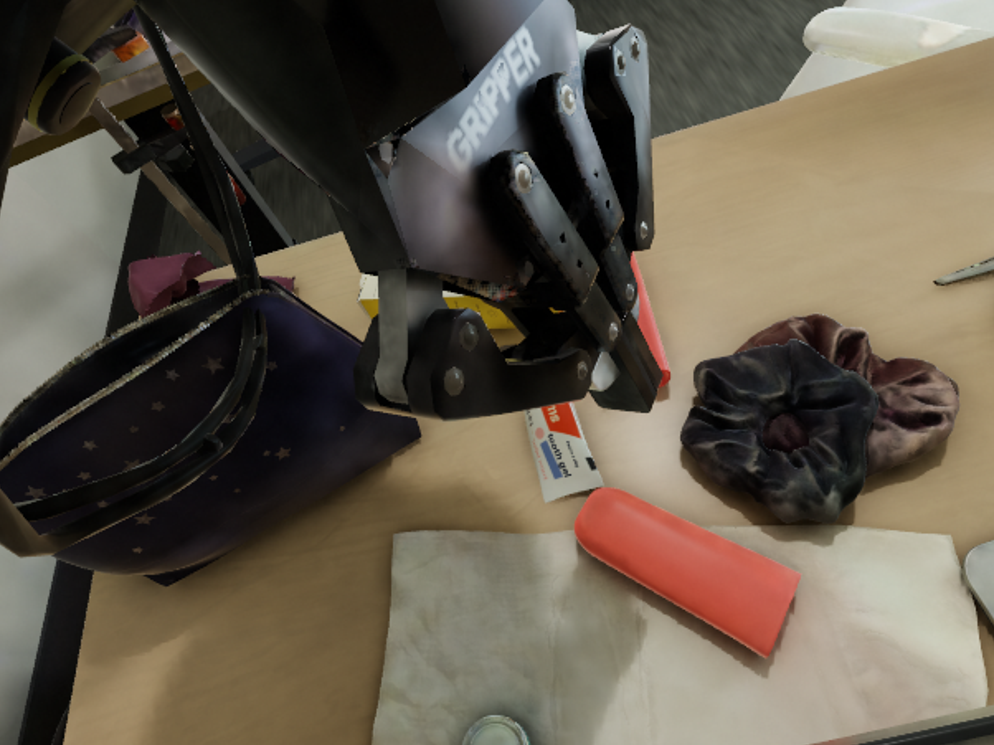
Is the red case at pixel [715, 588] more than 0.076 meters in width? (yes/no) no
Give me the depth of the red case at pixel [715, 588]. 0.260 meters
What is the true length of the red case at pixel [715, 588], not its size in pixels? 0.105 meters
